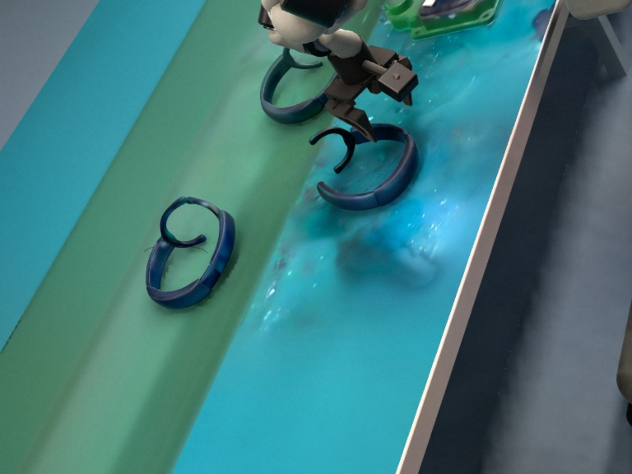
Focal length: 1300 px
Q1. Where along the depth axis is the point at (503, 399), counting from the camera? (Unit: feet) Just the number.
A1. 8.3

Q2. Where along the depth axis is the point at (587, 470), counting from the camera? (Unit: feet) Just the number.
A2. 7.5

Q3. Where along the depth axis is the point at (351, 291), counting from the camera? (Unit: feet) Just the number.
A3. 5.8

